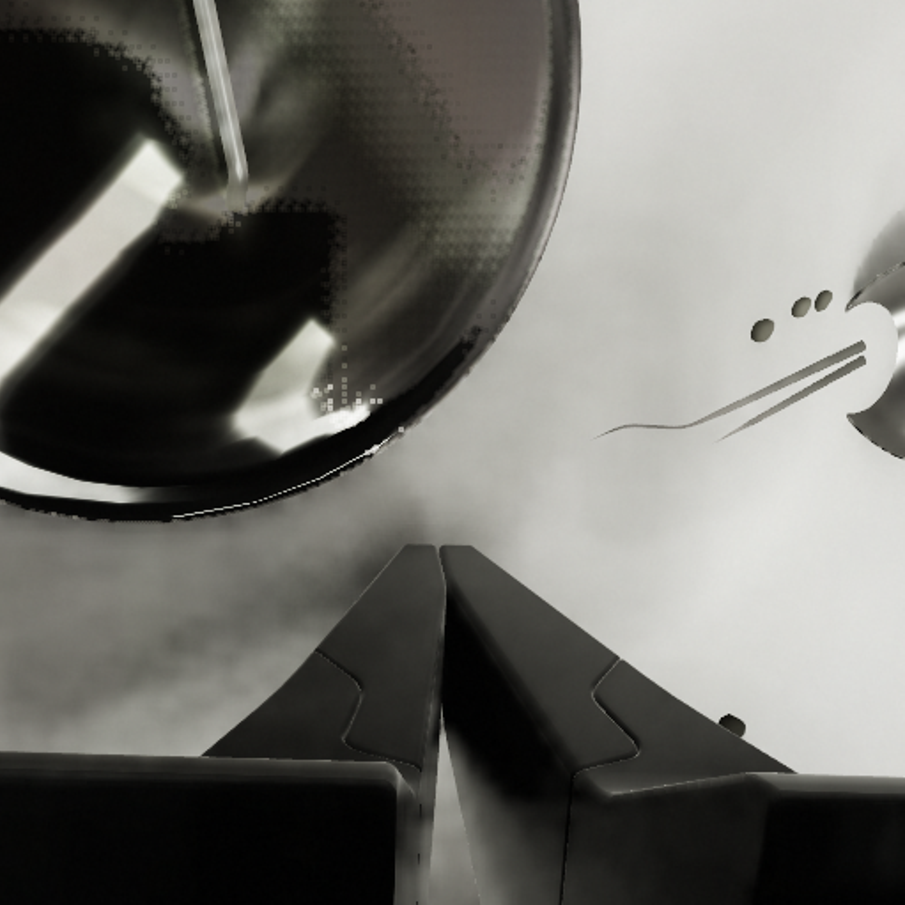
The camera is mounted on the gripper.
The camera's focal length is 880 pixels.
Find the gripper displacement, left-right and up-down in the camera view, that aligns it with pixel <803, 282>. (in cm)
right: 5.7 cm, up: 3.3 cm
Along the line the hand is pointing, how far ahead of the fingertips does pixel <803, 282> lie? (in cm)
3.3 cm
